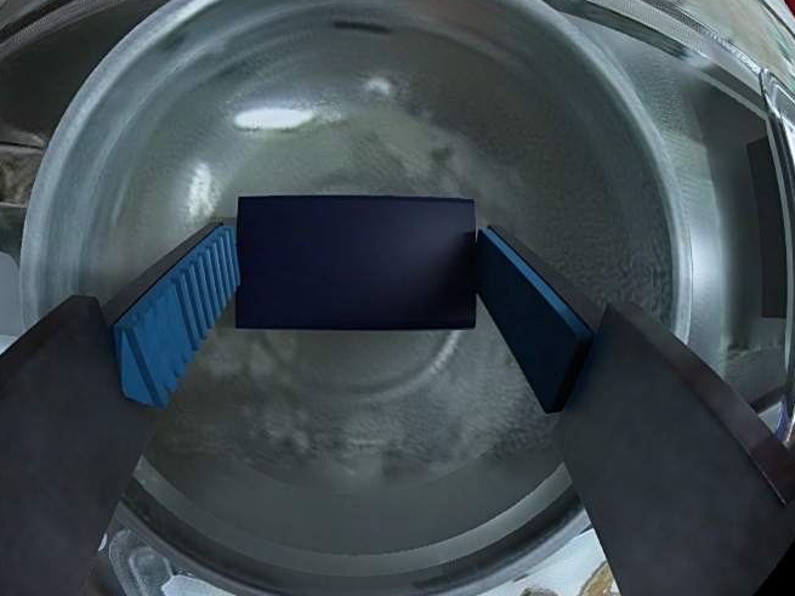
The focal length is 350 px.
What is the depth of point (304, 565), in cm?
7.4
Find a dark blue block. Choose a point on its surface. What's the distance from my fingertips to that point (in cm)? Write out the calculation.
Where the fingertips would meet: pixel (354, 254), depth ≈ 8.8 cm
Dark blue block: pixel (391, 247), depth ≈ 8.8 cm
Forward = object depth − fingertip depth = 8.8 − 8.8 = 0.0 cm
Right of the fingertips ≈ 0.9 cm
Down from the fingertips ≈ -0.2 cm
Total distance = √(forward² + right² + down²) = √(0.0² + 0.9² + (-0.2)²) = 0.9 cm
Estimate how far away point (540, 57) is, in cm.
8.8
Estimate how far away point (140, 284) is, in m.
0.051
